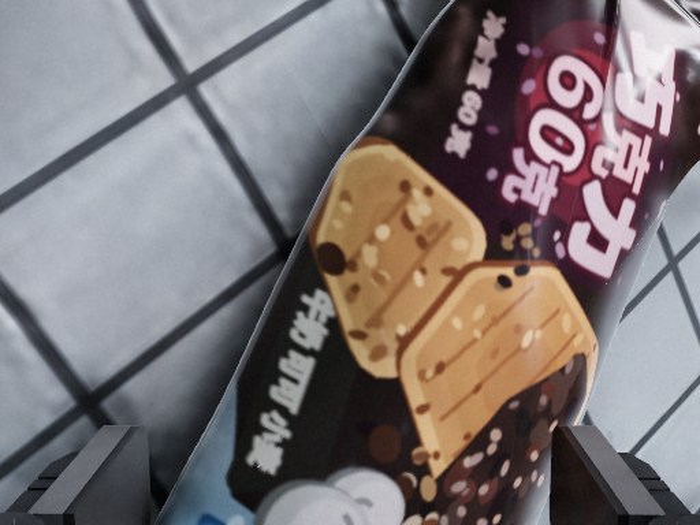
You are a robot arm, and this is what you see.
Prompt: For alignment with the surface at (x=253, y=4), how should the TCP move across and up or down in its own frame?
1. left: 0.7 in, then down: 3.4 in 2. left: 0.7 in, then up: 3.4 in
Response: 2. left: 0.7 in, then up: 3.4 in

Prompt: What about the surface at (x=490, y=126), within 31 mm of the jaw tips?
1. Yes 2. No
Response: 2. No

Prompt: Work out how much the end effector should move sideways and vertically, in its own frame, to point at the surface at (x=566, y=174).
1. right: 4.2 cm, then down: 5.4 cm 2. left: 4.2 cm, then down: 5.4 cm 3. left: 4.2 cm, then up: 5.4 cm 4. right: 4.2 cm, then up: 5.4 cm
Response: 4. right: 4.2 cm, then up: 5.4 cm

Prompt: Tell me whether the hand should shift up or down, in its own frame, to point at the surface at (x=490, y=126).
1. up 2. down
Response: 1. up

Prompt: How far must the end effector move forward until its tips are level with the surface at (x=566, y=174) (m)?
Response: 0.016 m

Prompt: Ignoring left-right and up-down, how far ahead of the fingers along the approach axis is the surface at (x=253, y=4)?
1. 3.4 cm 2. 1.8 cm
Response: 2. 1.8 cm

